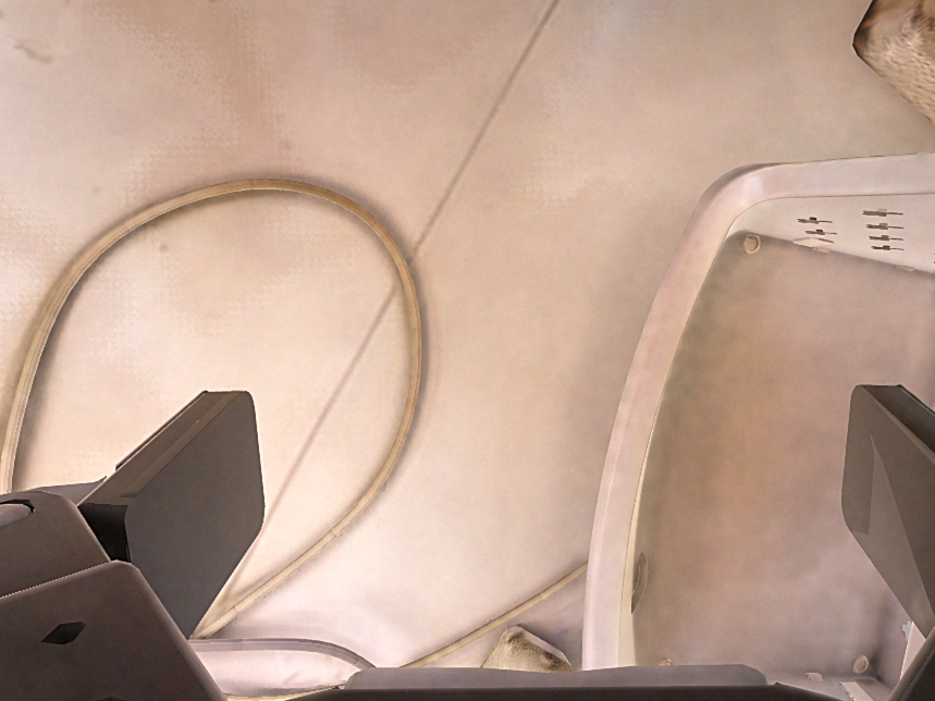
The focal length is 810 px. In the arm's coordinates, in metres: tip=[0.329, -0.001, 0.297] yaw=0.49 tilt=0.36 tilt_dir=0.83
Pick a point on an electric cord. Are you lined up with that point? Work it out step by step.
Electric cord: at (354, 513)
Where the gripper would land: (344, 270)
Gap right in the image ≈ 0.001 m
Gap up in the image ≈ -0.136 m
Image right, in the arm's axes = (cos(yaw), sin(yaw)) = (cos(0.49), sin(0.49)) = (0.882, 0.471)
Image up, in the arm's axes = (-sin(yaw), cos(yaw)) = (-0.471, 0.882)
Move = gap right · image right + gap up · image up = 0.001 · (0.882, 0.471) + (-0.136) · (-0.471, 0.882) = (0.065, -0.119) m
New position = tip + move = (0.329, -0.001) + (0.065, -0.119) = (0.394, -0.120) m
Length of the move = √(0.065² + (-0.119)²) = 0.136 m
Lined up (within 0.02 m)? 0.136 ≥ 0.02, so no
